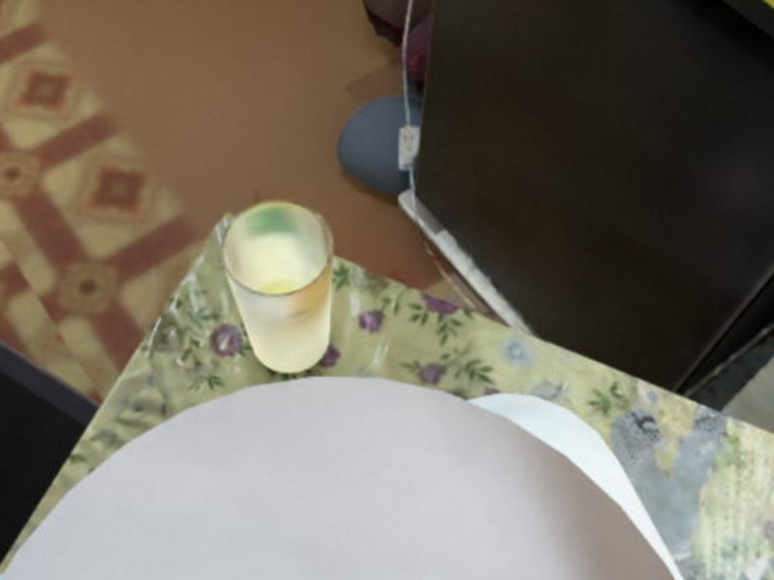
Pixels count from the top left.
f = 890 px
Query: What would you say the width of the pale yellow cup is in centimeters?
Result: My estimate is 6.2 centimetres.
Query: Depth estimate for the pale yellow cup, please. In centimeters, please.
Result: Estimated at 58.1 centimetres.
